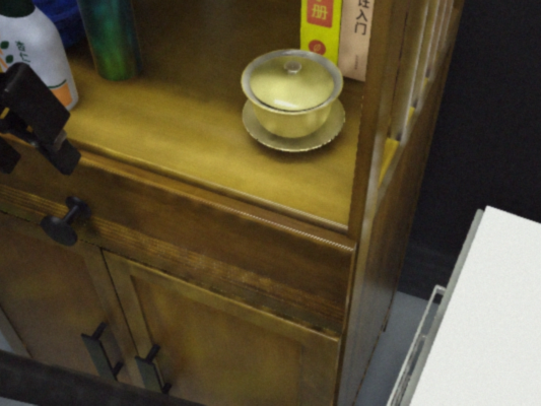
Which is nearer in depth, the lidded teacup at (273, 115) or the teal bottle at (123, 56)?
The lidded teacup
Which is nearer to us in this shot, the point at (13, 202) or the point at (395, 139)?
The point at (395, 139)
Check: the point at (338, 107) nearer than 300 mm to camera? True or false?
False
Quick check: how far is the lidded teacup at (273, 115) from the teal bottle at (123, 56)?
207 mm
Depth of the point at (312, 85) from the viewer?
632 mm
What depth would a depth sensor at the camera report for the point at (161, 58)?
783 mm
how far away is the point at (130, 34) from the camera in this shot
721 mm
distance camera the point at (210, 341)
888 mm
